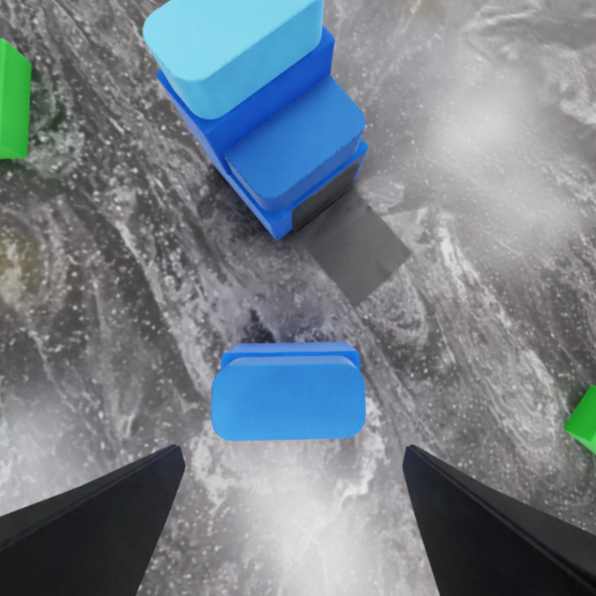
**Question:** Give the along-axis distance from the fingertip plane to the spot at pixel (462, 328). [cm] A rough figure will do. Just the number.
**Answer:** 8

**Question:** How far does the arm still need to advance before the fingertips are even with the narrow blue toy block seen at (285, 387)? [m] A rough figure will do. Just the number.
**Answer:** 0.02

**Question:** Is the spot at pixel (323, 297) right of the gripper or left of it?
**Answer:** right

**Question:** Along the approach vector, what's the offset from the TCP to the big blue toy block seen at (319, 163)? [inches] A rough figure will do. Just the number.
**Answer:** 3

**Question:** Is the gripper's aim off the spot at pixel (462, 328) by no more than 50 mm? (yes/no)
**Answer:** No

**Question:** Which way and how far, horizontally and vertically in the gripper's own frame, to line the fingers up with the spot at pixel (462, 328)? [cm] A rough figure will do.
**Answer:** 9 right and 1 down

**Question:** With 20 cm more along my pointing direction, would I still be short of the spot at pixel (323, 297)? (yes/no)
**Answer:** No

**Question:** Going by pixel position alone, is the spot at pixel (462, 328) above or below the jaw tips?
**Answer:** Above

